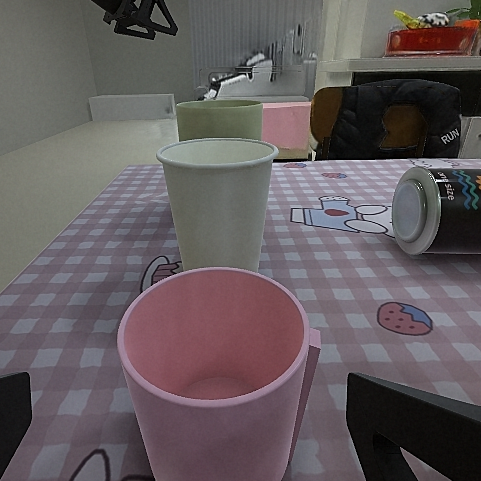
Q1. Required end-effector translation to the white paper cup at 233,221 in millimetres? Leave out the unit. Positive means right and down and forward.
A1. [14, -39, 103]

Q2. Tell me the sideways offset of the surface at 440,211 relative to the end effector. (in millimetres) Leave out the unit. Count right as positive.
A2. 155

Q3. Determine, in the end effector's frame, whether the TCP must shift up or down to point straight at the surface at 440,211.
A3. up

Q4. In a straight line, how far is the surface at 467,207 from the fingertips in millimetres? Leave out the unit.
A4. 226

